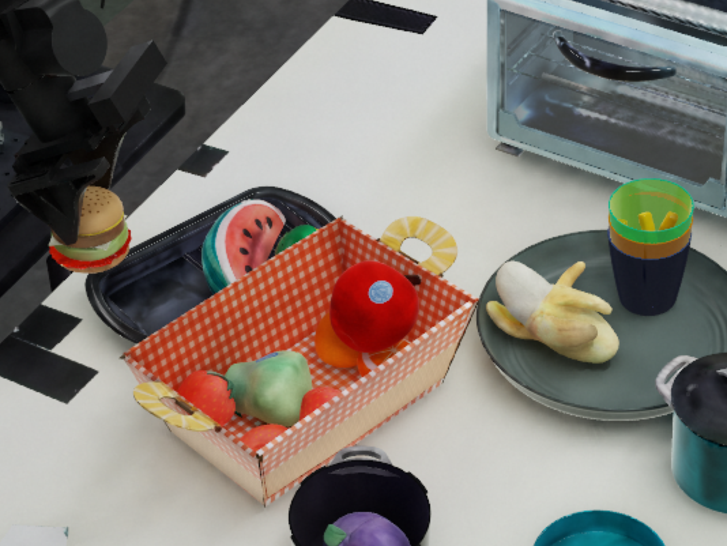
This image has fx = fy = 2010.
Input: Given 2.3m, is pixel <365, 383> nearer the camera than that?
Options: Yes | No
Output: Yes
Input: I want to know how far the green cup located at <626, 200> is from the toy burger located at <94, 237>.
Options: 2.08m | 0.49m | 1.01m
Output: 0.49m
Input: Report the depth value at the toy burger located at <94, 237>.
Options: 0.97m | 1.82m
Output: 1.82m
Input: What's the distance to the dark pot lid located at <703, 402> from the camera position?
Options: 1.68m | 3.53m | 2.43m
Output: 1.68m
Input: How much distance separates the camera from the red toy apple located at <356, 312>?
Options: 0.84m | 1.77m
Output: 1.77m
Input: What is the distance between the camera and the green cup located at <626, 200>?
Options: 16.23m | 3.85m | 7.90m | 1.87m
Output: 1.87m
